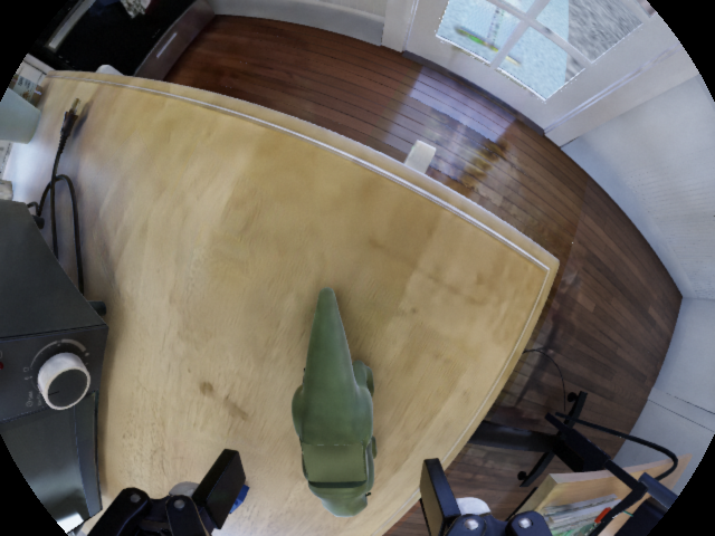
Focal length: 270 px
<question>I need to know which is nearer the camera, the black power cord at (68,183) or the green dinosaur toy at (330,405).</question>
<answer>green dinosaur toy</answer>
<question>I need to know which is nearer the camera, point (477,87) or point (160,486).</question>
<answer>point (160,486)</answer>
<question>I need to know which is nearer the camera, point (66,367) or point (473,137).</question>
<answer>point (66,367)</answer>
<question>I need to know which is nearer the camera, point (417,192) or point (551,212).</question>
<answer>point (417,192)</answer>
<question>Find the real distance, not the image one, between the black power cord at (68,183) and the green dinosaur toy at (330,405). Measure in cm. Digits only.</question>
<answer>30.5</answer>
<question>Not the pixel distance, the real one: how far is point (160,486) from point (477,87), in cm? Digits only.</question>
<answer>163.2</answer>
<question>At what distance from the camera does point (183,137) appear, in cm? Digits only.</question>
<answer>15.7</answer>
